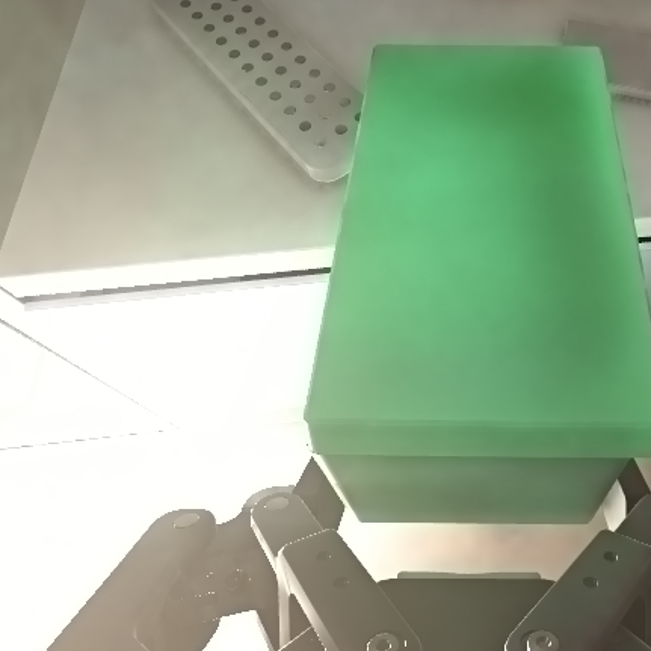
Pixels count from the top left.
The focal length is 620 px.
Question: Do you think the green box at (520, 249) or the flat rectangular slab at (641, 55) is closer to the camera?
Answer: Looks like the green box.

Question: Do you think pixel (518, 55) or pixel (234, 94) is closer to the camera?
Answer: Looks like pixel (518, 55).

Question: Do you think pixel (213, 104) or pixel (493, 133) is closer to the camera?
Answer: Looks like pixel (493, 133).

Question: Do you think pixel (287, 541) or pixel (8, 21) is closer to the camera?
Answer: Looks like pixel (287, 541).

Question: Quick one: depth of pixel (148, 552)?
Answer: Maybe 15.7 centimetres.

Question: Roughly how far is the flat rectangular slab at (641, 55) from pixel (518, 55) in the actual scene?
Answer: ~17.7 centimetres

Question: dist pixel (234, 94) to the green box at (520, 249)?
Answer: About 24.5 centimetres.

